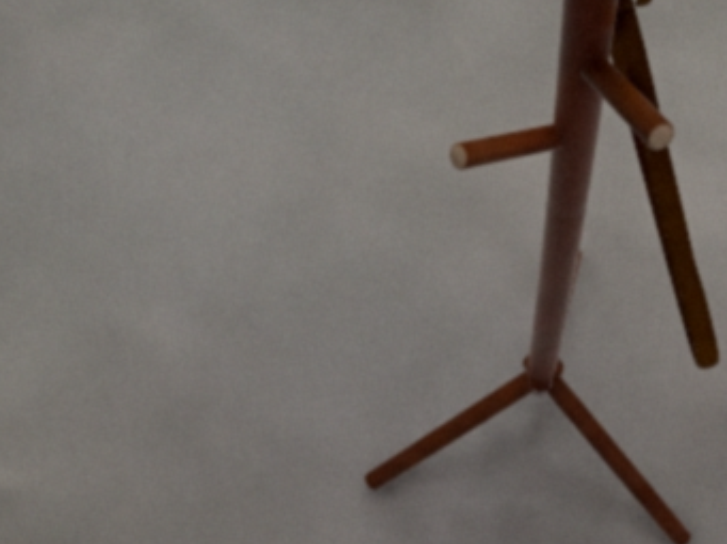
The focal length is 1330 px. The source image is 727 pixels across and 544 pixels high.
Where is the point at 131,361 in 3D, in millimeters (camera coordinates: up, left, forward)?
(-119, 307, 1797)

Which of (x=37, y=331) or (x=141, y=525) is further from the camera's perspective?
(x=37, y=331)

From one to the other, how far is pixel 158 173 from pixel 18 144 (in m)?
0.210

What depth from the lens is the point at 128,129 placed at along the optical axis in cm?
192.3

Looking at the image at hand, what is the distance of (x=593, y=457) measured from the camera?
1689mm

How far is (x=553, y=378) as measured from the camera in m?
1.496

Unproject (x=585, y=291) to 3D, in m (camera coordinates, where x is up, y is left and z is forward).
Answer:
(-0.026, -0.297, 1.771)

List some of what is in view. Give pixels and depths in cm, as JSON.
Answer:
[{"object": "brown wooden coat rack", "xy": [580, 107], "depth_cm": 87.4}, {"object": "brown clothes hanger", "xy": [664, 180], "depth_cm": 80.8}]

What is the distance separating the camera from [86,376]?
179.5 centimetres

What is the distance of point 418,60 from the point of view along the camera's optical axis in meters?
1.921

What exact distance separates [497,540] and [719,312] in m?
0.424

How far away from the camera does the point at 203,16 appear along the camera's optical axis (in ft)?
6.496

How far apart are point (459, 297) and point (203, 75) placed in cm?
50.2

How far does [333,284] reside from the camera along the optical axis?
180.9 centimetres

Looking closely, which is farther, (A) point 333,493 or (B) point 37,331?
(B) point 37,331

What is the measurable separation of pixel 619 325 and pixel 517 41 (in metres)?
0.452

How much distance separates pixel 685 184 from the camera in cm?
181.3
